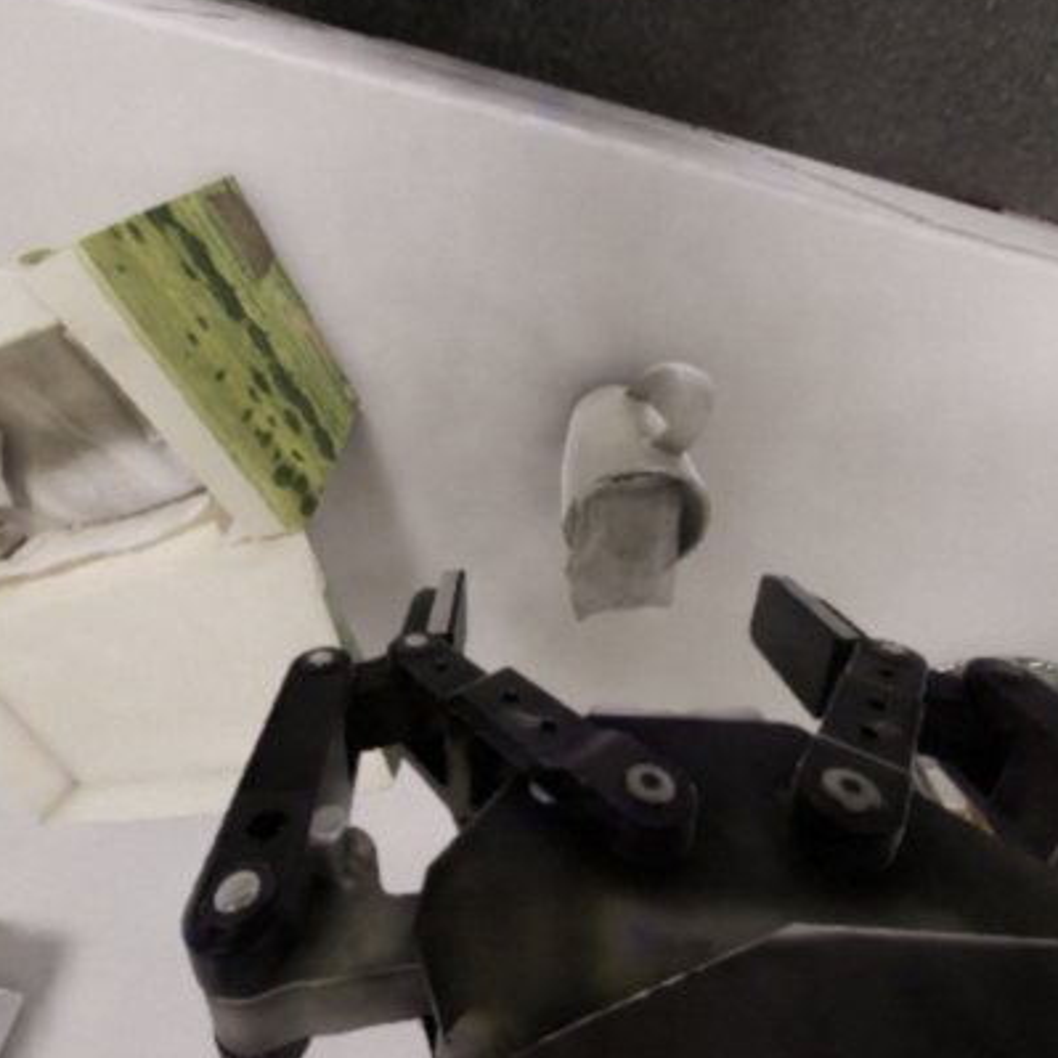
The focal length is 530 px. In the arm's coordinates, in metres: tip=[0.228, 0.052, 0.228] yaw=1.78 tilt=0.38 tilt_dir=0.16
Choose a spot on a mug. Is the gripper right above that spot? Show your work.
Mug: at (627, 446)
Spot straight below the gripper: (563, 347)
Error right in the image ≈ 0.026 m
Error up in the image ≈ -0.013 m
Image right, in the arm's axes = (cos(yaw), sin(yaw)) = (cos(1.78), sin(1.78)) = (-0.208, 0.978)
Image up, in the arm's axes = (-sin(yaw), cos(yaw)) = (-0.978, -0.208)
Move = error right × image right + error up × image up = 0.026 × (-0.208, 0.978) + (-0.013) × (-0.978, -0.208) = (0.007, 0.028) m
New position = tip + move = (0.228, 0.052) + (0.007, 0.028) = (0.235, 0.080) m
Length of the move = √(0.007² + 0.028²) = 0.029 m
Lined up (within 0.02 m)? 0.029 ≥ 0.02, so no
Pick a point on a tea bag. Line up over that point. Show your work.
Tea bag: at (621, 515)
Spot straight below the gripper: (563, 347)
Error right in the image ≈ 0.023 m
Error up in the image ≈ -0.035 m
Image right, in the arm's axes = (cos(yaw), sin(yaw)) = (cos(1.78), sin(1.78)) = (-0.208, 0.978)
Image up, in the arm's axes = (-sin(yaw), cos(yaw)) = (-0.978, -0.208)
Move = error right × image right + error up × image up = 0.023 × (-0.208, 0.978) + (-0.035) × (-0.978, -0.208) = (0.029, 0.030) m
New position = tip + move = (0.228, 0.052) + (0.029, 0.030) = (0.257, 0.082) m
Length of the move = √(0.029² + 0.030²) = 0.042 m
Already lined up (within 0.02 m)? 0.042 ≥ 0.02, so no
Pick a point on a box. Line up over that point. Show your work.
Box: at (149, 674)
Spot straight below the gripper: (563, 347)
Error right in the image ≈ -0.230 m
Error up in the image ≈ -0.134 m
Image right, in the arm's axes = (cos(yaw), sin(yaw)) = (cos(1.78), sin(1.78)) = (-0.208, 0.978)
Image up, in the arm's axes = (-sin(yaw), cos(yaw)) = (-0.978, -0.208)
Move = error right × image right + error up × image up = -0.230 × (-0.208, 0.978) + (-0.134) × (-0.978, -0.208) = (0.179, -0.197) m
New position = tip + move = (0.228, 0.052) + (0.179, -0.197) = (0.407, -0.145) m
Length of the move = √(0.179² + (-0.197)²) = 0.266 m
Already lined up (within 0.02 m)? 0.266 ≥ 0.02, so no
